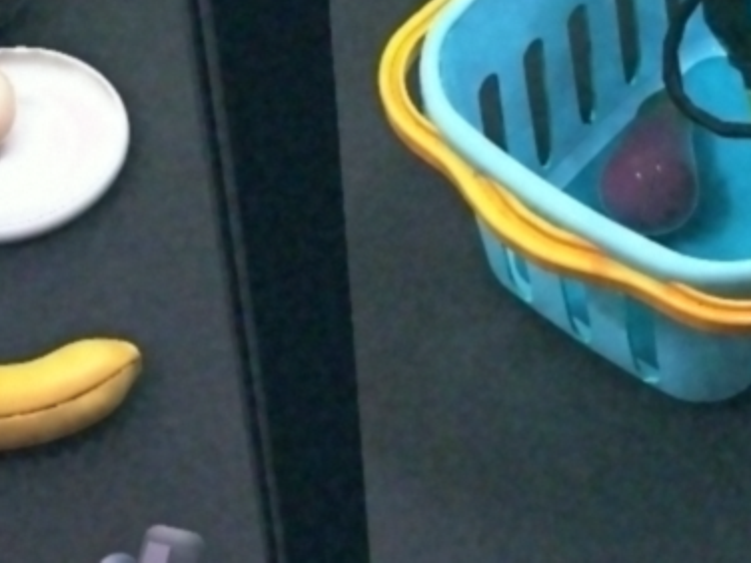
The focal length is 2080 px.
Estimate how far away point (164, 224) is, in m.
0.884
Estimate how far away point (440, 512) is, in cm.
80.4
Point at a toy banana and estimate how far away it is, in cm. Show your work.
Position in the image: (86, 386)
Opposite edges: (20, 363), (31, 444)
Size in pixels = sqrt((31 - 20)**2 + (444 - 363)**2) = 82 px
Actual size ~ 3.1 cm
Depth = focal length * actual size / size in pixels = 2080 * 3.1 / 82 = 78.6 cm
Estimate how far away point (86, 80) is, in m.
0.929
